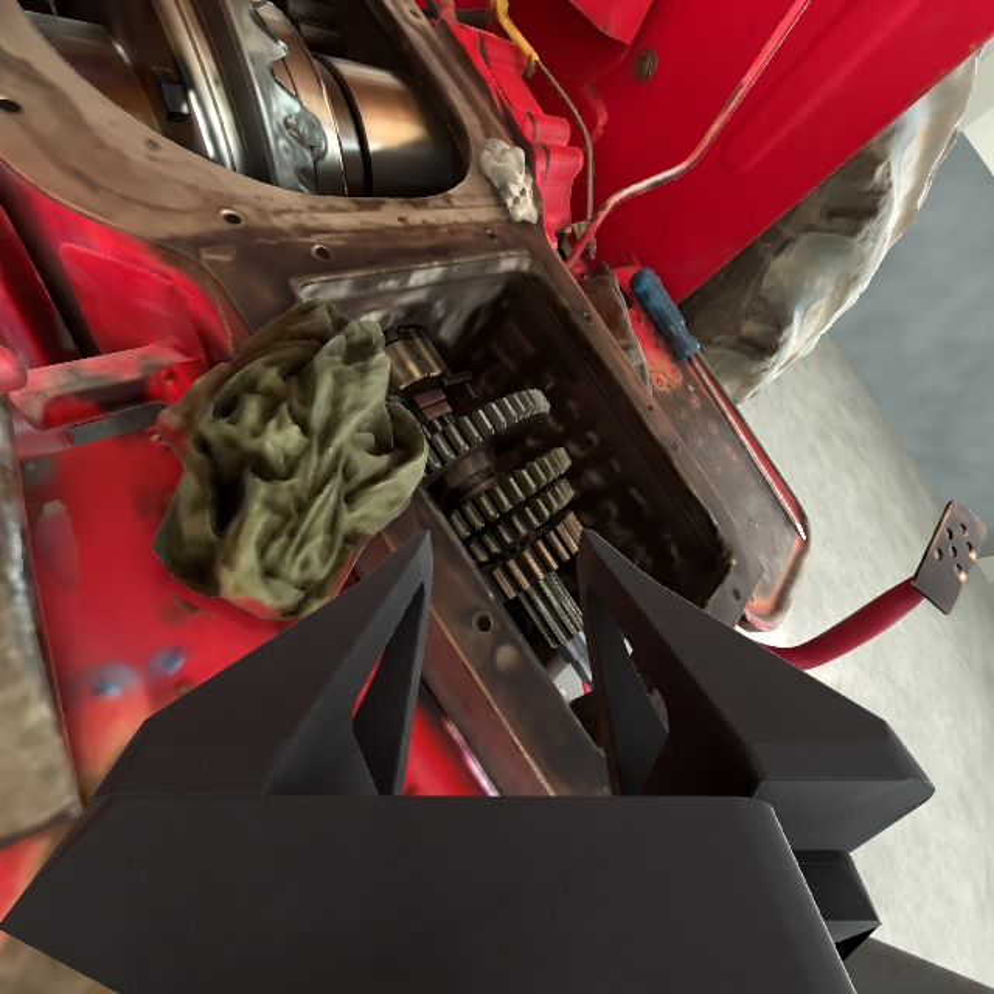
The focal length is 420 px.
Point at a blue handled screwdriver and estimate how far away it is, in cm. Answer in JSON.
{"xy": [656, 297], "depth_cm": 51.1}
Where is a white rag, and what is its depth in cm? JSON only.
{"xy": [500, 154], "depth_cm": 34.3}
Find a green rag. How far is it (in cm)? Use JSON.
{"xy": [286, 409], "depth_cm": 17.9}
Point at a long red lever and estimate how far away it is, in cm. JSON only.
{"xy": [744, 83], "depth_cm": 35.0}
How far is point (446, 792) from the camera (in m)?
0.233
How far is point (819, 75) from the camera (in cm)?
41.2
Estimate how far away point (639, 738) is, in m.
0.091
